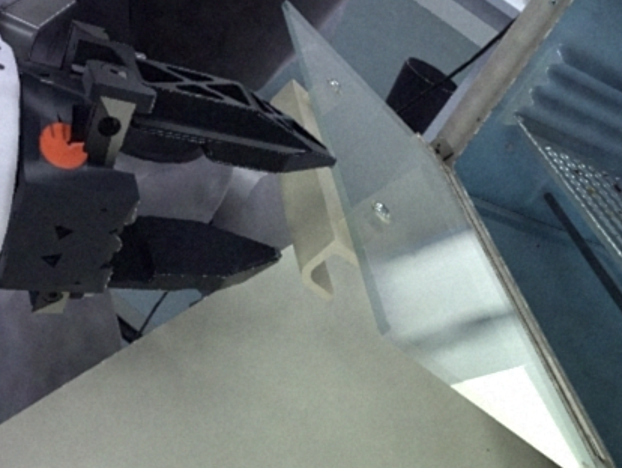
Looking through the camera, point 153,224 is about 22.9 centimetres away.
The straight-line distance between point 69,465 and point 153,224 is 8.3 centimetres.
The z-distance from the camera to point 184,241 is 23.0 centimetres.
From the lens, point 549,91 is about 40.2 centimetres away.
